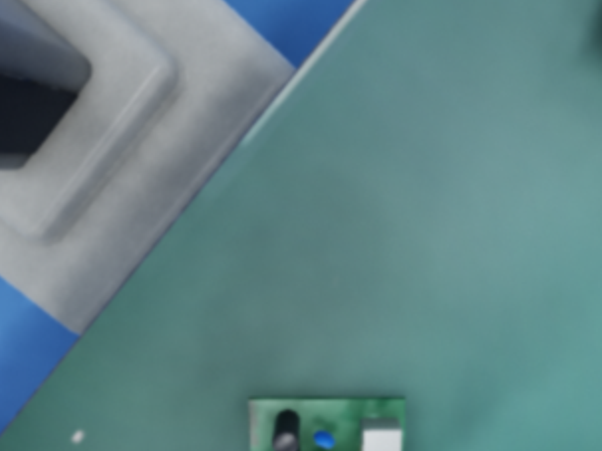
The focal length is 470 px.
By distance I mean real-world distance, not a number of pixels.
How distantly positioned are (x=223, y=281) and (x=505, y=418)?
0.317 ft

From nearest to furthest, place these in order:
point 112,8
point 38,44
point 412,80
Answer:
point 412,80 → point 38,44 → point 112,8

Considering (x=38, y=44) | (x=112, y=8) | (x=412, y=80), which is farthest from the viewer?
(x=112, y=8)

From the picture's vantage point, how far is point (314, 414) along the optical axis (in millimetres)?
141

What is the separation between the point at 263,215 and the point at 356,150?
0.105 feet

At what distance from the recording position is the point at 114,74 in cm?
58.3

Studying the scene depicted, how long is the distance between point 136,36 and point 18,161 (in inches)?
8.07

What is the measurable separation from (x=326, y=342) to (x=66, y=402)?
0.08m

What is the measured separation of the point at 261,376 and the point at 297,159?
66mm

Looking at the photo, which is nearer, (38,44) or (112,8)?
(38,44)

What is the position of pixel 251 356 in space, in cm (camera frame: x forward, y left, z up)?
(14.1, 1.5, -4.1)

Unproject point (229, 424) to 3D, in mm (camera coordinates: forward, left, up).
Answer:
(144, 23, -63)

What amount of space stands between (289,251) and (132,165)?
1.808ft

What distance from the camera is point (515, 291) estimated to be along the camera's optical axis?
136mm

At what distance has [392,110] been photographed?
13.1 centimetres

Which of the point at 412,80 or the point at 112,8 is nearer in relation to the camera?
the point at 412,80

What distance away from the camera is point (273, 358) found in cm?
14.1

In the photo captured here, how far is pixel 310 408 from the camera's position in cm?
14.0

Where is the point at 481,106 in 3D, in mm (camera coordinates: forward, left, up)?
(130, -49, 32)

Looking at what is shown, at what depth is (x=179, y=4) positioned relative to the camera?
610mm

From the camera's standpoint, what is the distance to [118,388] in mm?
144

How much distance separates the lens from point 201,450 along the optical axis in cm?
14.5
